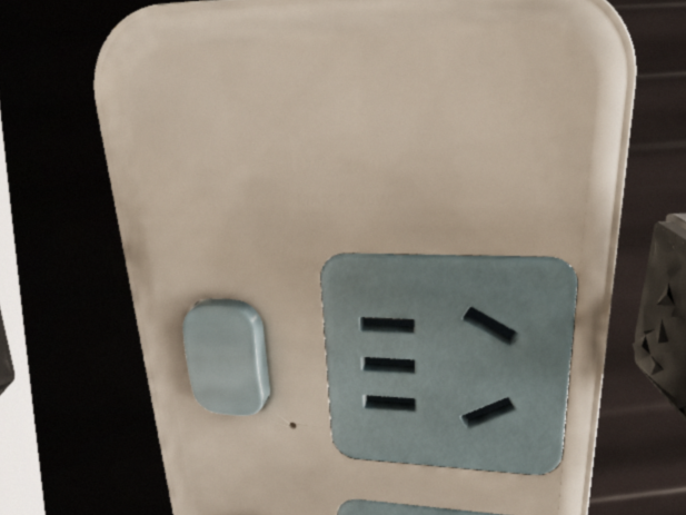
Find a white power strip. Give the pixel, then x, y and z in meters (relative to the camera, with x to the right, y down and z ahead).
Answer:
(334, 395), at (-0.001, 0.021, 0.098)

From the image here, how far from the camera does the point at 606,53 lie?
2.99 inches

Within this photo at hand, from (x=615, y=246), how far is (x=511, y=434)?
30 millimetres

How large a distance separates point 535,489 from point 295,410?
37mm

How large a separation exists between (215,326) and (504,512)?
0.052 meters

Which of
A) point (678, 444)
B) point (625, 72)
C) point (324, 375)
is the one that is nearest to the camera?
point (625, 72)

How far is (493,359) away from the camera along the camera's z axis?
3.57 inches

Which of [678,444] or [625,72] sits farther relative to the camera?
[678,444]

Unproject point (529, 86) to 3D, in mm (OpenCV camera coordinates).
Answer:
(22, -20, 78)

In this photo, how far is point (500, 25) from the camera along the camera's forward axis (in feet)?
0.252

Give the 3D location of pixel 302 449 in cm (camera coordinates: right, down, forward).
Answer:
(-0.6, 3.0, 10.3)

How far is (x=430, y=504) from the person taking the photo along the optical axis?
3.98 inches

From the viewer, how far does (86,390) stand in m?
1.443

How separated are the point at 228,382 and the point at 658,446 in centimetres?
167.4

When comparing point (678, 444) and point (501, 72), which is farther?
point (678, 444)

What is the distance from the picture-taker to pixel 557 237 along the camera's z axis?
8.3 centimetres

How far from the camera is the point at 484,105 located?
0.080m

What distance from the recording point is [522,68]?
7.8 centimetres
